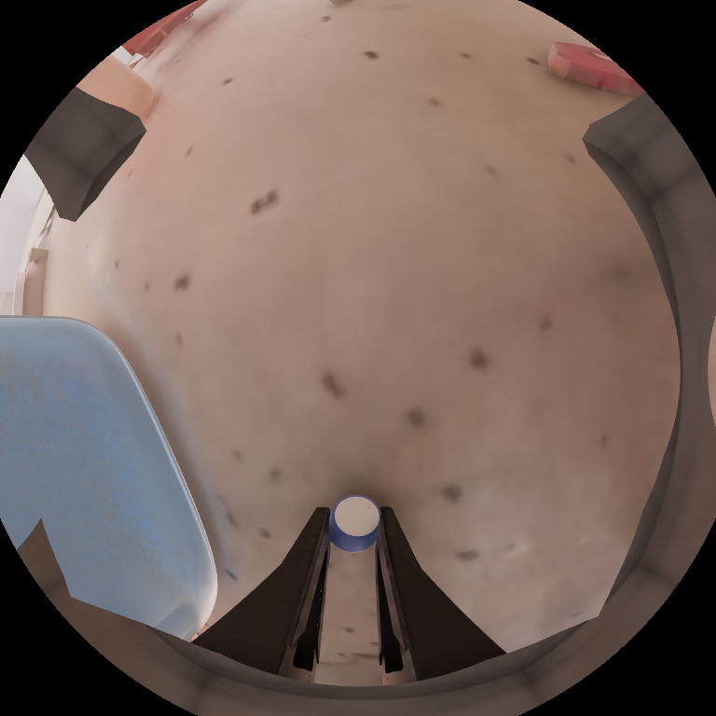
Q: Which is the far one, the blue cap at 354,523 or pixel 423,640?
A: Between pixel 423,640 and the blue cap at 354,523, the one that lies farther from the camera is the blue cap at 354,523.
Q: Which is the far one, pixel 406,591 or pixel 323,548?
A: Between pixel 323,548 and pixel 406,591, the one that lies farther from the camera is pixel 323,548.
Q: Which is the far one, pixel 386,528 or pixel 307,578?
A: Between pixel 307,578 and pixel 386,528, the one that lies farther from the camera is pixel 386,528.
